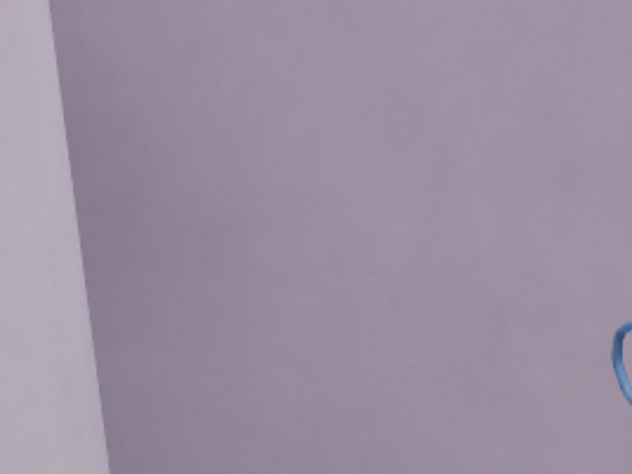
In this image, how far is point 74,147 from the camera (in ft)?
5.983

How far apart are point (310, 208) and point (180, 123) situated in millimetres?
63

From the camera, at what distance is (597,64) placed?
5.968 feet

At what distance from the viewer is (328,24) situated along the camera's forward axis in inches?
71.20

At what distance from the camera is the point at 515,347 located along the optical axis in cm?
186.3

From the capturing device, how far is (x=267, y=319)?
1.854 meters

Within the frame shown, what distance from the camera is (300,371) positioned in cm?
186.3

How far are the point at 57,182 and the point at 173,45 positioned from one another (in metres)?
0.086

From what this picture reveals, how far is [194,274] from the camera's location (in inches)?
72.66

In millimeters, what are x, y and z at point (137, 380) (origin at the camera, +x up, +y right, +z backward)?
(-58, -71, -1862)

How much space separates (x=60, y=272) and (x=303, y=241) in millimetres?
146

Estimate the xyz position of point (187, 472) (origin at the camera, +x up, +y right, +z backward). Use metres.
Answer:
(-0.096, -0.052, -1.877)

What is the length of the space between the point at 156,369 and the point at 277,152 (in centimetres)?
10.4

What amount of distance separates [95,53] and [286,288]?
0.125 m

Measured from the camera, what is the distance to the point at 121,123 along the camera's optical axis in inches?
71.68

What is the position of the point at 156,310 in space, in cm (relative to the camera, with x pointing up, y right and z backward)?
(-2.9, -6.3, -185.0)

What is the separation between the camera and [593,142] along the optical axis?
1.831 m
